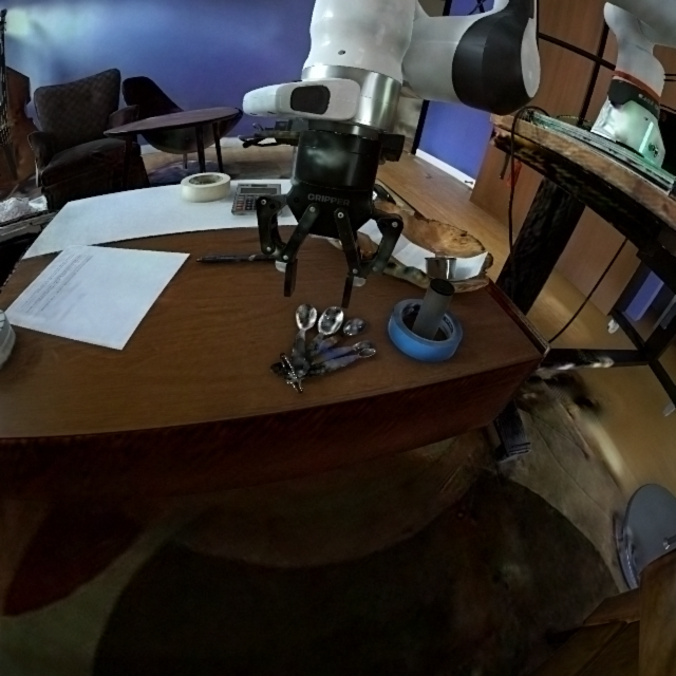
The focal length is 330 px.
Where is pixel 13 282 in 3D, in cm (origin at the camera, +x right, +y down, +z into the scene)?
(-58.1, -9.9, 37.9)

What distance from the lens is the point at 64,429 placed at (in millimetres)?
245

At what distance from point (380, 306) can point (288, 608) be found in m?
0.560

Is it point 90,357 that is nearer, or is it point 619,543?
point 90,357

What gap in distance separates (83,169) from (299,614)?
187.0cm

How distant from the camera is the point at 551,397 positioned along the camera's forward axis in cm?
92.6

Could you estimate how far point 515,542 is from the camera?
58.4 centimetres

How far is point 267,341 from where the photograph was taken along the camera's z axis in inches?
14.83

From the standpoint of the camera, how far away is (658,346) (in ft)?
3.201

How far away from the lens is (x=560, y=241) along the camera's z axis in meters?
0.543

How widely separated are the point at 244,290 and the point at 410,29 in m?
0.370

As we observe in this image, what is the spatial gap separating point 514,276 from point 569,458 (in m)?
0.580

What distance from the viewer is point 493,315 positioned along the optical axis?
488 mm

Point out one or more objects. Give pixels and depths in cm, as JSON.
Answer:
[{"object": "white board", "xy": [73, 229], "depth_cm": 50.9}, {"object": "small grey cylinder", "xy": [424, 323], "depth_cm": 39.2}, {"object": "paper sheet", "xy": [110, 303], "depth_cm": 38.0}]

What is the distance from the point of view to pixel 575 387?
3.267 feet

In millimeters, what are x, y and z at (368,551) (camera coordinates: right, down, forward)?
(60, 425, 559)

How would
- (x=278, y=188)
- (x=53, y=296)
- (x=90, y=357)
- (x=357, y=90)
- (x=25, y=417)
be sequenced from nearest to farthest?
(x=357, y=90) < (x=25, y=417) < (x=90, y=357) < (x=53, y=296) < (x=278, y=188)

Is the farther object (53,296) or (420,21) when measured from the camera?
(53,296)
